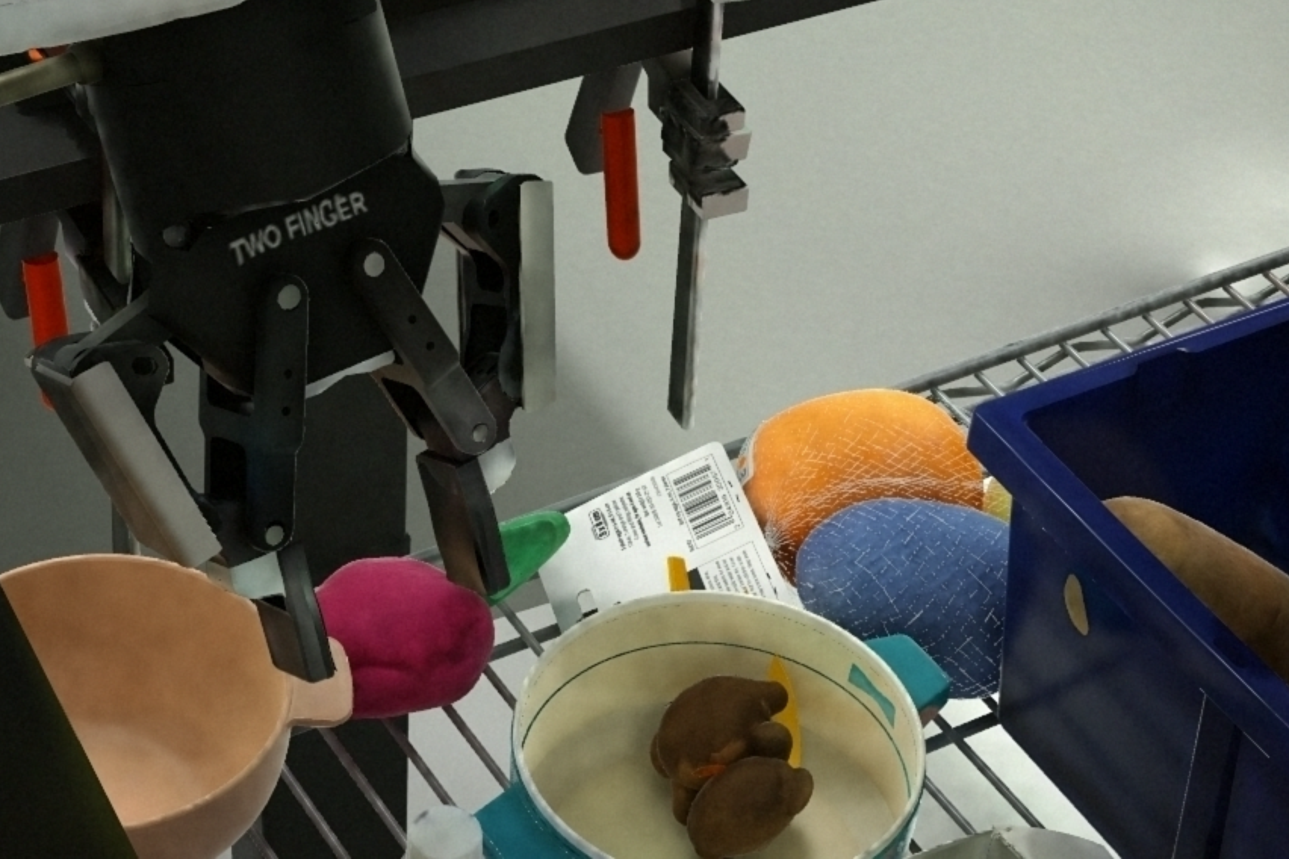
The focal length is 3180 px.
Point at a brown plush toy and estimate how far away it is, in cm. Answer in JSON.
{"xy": [758, 787], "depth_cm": 97.4}
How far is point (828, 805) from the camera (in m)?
1.012
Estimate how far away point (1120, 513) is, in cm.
94.4
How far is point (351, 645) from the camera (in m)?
1.008
